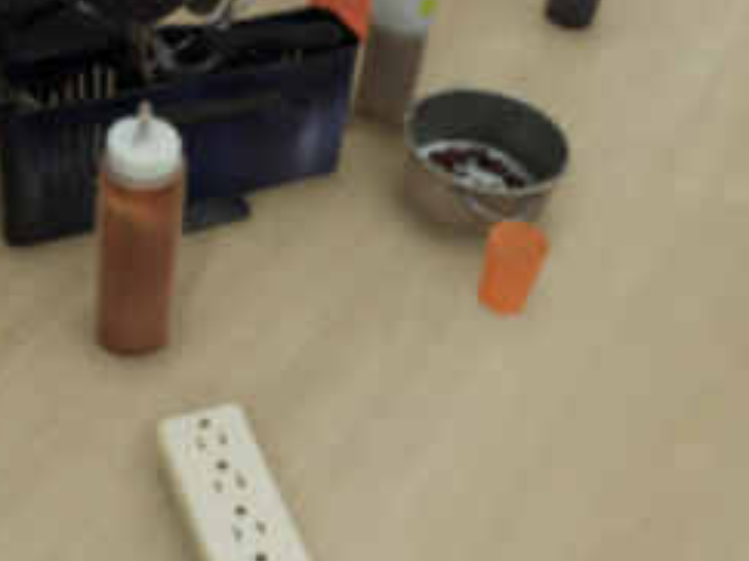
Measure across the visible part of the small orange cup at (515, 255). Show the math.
Actual size ≈ 6.2 cm
Edges: (501, 313), (524, 222)
Size in the image = √((524 − 501)² + (313 − 222)²) = 94 px
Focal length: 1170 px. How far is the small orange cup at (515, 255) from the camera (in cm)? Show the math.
Distance from the camera = focal length × actual size ÷ size in the image = 1170 × 6.2 ÷ 94 = 77.2 cm
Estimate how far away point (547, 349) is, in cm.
76.0
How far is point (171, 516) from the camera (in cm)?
63.0
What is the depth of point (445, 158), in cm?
89.5
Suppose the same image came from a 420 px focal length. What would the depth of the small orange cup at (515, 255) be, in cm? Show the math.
Distance from the camera = focal length × actual size ÷ size in the image = 420 × 6.2 ÷ 94 = 27.7 cm
